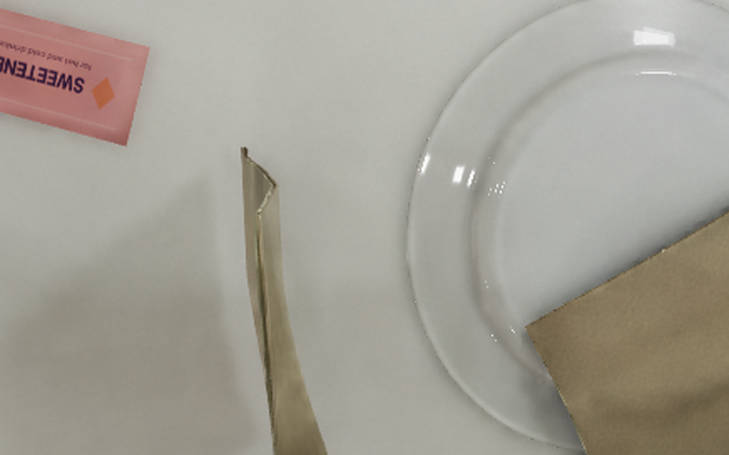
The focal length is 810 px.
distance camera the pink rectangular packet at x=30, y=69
28 cm
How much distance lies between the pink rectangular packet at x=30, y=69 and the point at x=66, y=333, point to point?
10 cm
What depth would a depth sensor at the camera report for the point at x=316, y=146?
31 cm
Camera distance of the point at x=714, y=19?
32 cm
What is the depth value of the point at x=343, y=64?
30 cm
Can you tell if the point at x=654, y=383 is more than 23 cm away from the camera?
yep
